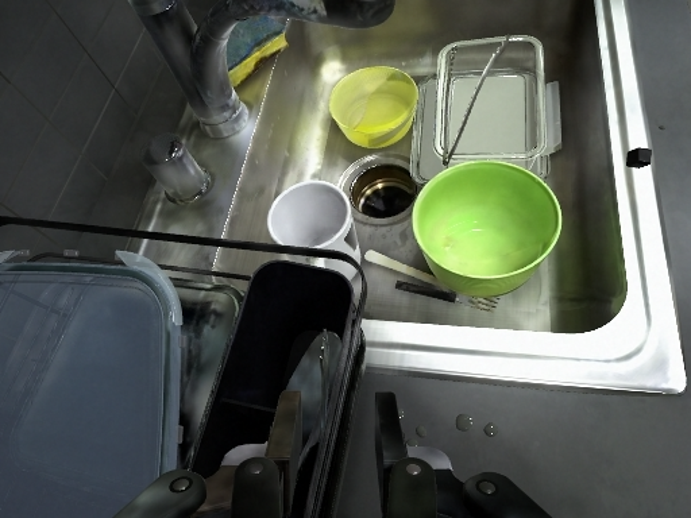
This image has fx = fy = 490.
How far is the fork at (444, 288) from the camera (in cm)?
55.6
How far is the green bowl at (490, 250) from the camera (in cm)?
50.7
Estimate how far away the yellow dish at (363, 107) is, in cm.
66.7
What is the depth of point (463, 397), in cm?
37.1
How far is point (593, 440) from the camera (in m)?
0.34
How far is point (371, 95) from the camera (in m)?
0.71
